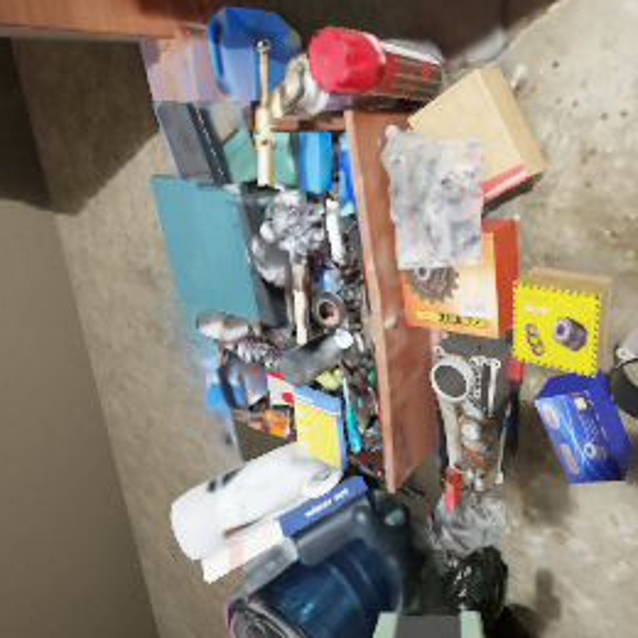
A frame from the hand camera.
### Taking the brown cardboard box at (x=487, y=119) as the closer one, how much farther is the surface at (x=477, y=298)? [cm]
9.9 cm

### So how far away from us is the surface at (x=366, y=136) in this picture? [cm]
67.4 cm

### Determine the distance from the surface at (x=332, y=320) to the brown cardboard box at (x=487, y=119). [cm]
42.5 cm

